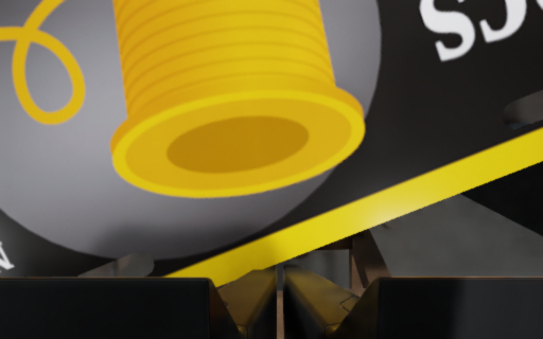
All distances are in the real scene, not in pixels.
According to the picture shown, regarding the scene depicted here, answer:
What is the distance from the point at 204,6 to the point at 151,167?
3.9 centimetres

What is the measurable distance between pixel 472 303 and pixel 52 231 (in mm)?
96

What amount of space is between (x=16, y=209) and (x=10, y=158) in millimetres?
12

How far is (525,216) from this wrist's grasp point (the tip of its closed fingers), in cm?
67.3

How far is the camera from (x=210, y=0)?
94mm

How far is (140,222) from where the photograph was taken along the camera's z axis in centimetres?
10.3

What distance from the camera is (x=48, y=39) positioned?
3.77 inches

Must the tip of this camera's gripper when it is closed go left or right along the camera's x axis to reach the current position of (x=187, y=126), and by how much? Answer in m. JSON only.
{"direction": "left", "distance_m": 0.022}

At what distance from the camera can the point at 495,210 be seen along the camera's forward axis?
2.457 ft

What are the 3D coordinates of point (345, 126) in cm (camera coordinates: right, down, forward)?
(1.7, -1.0, 9.8)

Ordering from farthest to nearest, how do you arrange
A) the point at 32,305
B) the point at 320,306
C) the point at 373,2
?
the point at 373,2, the point at 320,306, the point at 32,305

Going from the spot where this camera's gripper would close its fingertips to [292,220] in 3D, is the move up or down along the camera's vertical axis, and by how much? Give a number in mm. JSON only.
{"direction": "up", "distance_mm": 19}

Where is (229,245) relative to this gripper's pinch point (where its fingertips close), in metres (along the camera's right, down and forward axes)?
(-0.012, -0.013, -0.011)

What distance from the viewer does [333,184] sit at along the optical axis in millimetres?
101

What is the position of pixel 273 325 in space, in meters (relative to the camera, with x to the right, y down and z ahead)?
(0.000, 0.034, 0.093)

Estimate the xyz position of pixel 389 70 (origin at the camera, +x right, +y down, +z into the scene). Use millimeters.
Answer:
(27, -23, 96)

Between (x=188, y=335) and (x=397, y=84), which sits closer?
(x=188, y=335)

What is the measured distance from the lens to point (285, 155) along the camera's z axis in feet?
0.327

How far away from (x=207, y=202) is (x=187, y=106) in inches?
0.92

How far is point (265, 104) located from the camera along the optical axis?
9.8cm

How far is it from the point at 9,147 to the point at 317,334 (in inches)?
3.28

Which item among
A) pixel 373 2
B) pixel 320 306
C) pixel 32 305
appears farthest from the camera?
pixel 373 2

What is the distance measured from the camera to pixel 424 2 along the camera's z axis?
0.307 feet

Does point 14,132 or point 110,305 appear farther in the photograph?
point 14,132

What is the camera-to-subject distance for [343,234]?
0.103m
